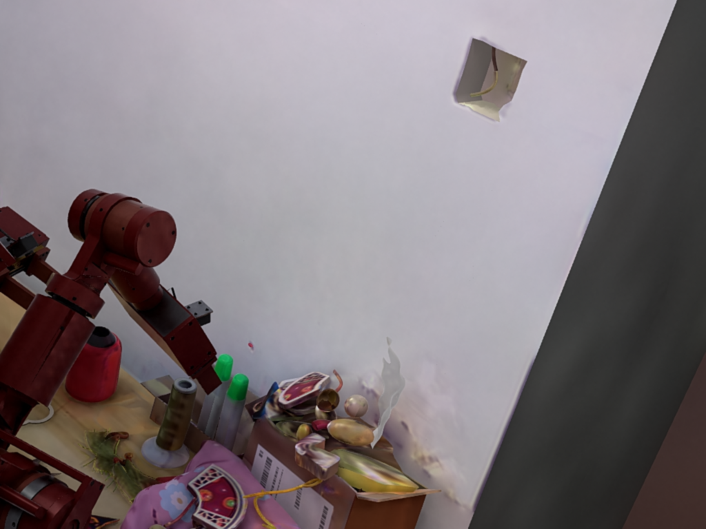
Q1. Report the depth value at the green tassel @ <106, 457>. Use a full sentence.
A1. The depth at the green tassel @ <106, 457> is 4.3 feet.

Q2. How far is the green capped bottle @ <231, 406> from where the picture was taken? Use a full sentence.
A2. The green capped bottle @ <231, 406> sits 4.3 feet from the camera.

Q3. How much distance separates the camera from the red fan pendant @ <221, 499>? Use a full sentence.
A3. Measured from the camera, the red fan pendant @ <221, 499> is 3.9 feet away.

Q4. am i right that the olive thread spool @ <171, 430> is further from camera than the surface at <628, 514>
Write 1 for yes and 0 for no.
A4. 0

Q5. How far does the camera sit from the surface at <623, 351>? Use a full sentence.
A5. Relative to the camera, the surface at <623, 351> sits at a depth of 4.8 feet.

Q6. how far away is the surface at <189, 387> from the camera in this shot
Use a full sentence.
A6. Measured from the camera, the surface at <189, 387> is 4.3 feet away.

Q7. The surface at <600, 291> is how far from the camera? Use a full sentence.
A7. The distance from the camera to the surface at <600, 291> is 4.1 feet.

